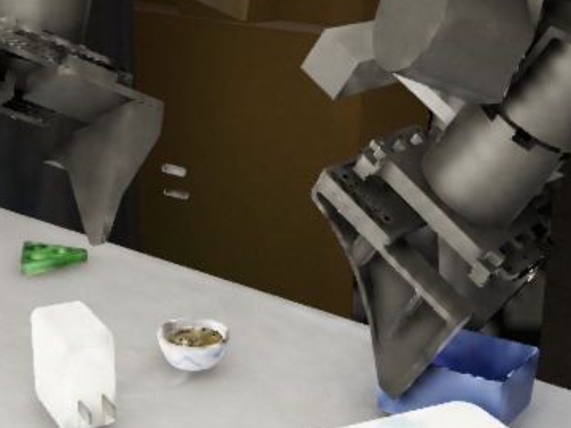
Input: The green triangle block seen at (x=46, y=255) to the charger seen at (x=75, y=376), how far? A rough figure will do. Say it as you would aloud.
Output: Twenty-six centimetres.
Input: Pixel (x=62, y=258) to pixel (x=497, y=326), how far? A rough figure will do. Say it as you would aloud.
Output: Forty-five centimetres.
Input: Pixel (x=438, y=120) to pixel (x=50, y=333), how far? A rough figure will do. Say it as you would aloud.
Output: Fifty-six centimetres.
